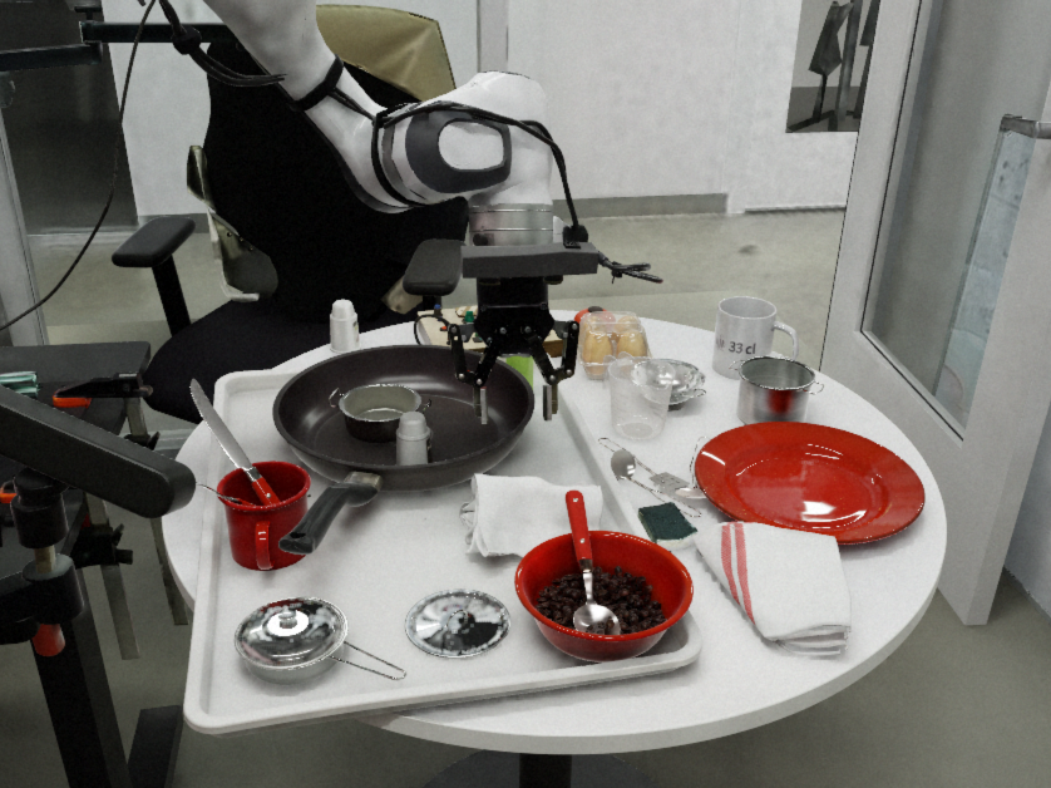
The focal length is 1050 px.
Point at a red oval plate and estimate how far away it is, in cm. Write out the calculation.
Pixel: (800, 492)
Opposite edges: (697, 454), (924, 505)
Apparent span = √((924 - 697)² + (505 - 454)²) = 233 px
Physical span ≈ 25.8 cm
Depth = focal length · physical span / apparent span = 1050 · 25.8 / 233 = 116.3 cm
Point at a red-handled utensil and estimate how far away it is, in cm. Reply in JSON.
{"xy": [582, 552], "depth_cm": 100.1}
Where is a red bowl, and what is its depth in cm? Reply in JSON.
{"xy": [544, 564], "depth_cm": 100.9}
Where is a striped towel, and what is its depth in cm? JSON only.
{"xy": [775, 566], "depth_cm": 102.2}
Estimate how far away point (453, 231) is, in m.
2.217
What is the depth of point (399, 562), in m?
1.072
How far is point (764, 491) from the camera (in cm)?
121.2
